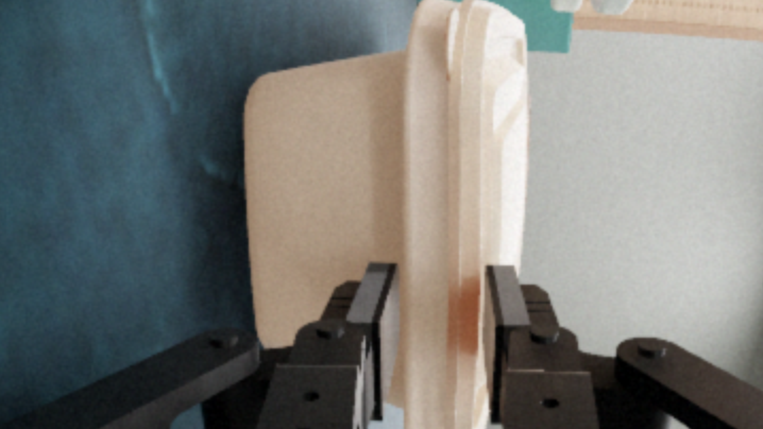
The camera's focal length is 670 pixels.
[INFO] the spot at pixel (441, 18) vertical alignment error from the gripper axis, hand camera (cm; use signs: + is down): -6.7
[INFO] lateral correction for the spot at pixel (366, 249): left
[INFO] fingertip plane to the spot at pixel (366, 249) (cm): 1.4
